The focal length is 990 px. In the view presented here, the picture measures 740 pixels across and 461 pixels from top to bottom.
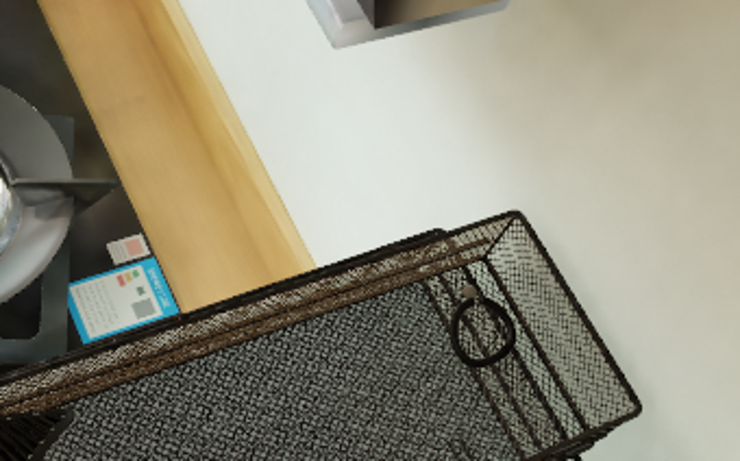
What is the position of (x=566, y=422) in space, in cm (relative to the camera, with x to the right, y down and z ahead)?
(9.7, 9.6, 49.5)

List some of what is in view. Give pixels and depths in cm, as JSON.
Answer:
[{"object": "black ring handle", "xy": [462, 309], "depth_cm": 50.5}]

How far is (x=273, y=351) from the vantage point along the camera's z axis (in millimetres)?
471

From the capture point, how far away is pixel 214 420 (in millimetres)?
445

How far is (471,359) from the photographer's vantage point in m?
0.49

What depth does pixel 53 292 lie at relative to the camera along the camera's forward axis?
0.74 meters

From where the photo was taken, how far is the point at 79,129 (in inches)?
32.53

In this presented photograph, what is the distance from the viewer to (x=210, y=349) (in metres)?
0.46

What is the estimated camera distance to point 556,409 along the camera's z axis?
1.631ft

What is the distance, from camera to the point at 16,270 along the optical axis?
70.0cm
